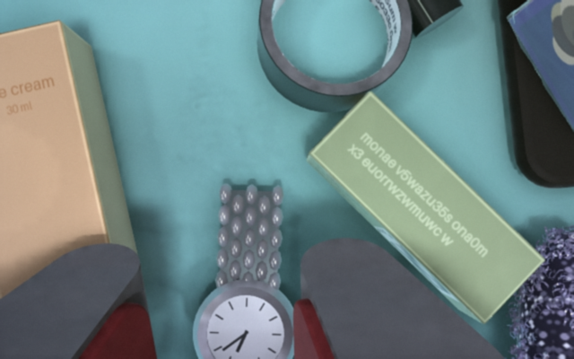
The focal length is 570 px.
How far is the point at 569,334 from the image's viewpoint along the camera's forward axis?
13.0 centimetres

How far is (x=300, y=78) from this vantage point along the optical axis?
0.141 metres

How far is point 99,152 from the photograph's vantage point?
0.140 metres

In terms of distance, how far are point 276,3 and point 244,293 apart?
0.247 ft

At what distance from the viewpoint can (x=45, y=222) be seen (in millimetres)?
133

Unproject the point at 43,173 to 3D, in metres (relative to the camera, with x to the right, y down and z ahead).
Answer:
(-0.057, -0.001, 0.133)

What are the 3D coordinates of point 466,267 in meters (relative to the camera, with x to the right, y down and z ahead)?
(0.042, 0.020, 0.134)

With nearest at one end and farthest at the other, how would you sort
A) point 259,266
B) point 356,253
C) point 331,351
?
point 331,351
point 356,253
point 259,266

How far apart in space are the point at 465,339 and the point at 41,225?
95mm

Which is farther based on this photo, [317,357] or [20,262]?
[20,262]

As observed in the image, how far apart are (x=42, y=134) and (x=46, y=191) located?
0.013 m

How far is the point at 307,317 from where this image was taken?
105 mm

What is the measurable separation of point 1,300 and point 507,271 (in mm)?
109

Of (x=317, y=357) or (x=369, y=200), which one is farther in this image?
(x=369, y=200)

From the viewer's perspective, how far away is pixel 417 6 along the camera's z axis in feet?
0.475

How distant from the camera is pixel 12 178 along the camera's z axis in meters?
0.133

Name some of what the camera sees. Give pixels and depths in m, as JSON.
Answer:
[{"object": "silver wristwatch", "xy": [231, 312], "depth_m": 0.146}, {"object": "dark ring", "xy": [275, 74], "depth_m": 0.146}, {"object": "green carton", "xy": [379, 157], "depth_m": 0.135}]

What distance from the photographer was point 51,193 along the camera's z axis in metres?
0.133
